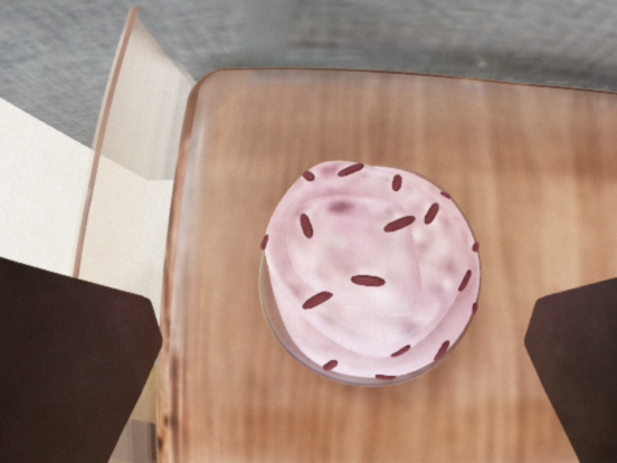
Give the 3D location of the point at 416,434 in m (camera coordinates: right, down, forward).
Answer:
(0.029, 0.056, 0.111)

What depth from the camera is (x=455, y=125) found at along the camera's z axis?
0.129 m

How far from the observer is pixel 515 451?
10.7cm

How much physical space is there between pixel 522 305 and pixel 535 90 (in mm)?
72

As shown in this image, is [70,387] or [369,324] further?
[369,324]

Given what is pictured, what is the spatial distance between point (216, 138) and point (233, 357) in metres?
0.066

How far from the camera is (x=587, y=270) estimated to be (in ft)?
0.379

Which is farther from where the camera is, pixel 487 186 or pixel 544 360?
pixel 487 186

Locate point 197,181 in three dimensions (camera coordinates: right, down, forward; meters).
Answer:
(-0.034, -0.015, 0.132)

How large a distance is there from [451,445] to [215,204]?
0.320 ft

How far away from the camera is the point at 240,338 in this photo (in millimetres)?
121

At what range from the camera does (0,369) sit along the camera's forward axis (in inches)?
1.59

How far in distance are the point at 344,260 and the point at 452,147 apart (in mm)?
74

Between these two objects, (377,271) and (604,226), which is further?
(604,226)

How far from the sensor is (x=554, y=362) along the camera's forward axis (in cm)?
6.6

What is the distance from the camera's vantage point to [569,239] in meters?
0.118

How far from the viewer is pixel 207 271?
12.6cm

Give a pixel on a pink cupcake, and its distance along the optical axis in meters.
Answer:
(380, 243), 0.072 meters
